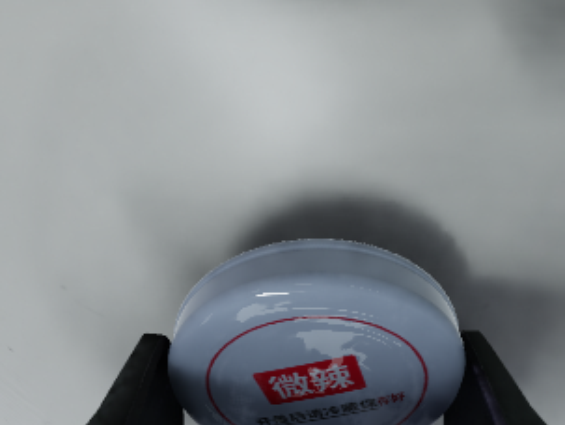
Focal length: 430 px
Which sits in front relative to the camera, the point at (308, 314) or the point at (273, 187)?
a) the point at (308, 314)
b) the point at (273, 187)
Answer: a
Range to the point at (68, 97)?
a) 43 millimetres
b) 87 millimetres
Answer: b
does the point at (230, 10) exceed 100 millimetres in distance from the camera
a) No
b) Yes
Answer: a
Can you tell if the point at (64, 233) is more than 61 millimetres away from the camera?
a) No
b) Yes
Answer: b
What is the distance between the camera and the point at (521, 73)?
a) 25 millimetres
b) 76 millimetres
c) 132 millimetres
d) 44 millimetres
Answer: b
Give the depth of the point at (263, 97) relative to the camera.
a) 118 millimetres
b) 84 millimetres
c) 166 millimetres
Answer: b
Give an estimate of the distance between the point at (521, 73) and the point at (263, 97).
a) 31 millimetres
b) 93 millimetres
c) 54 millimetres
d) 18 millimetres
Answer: c
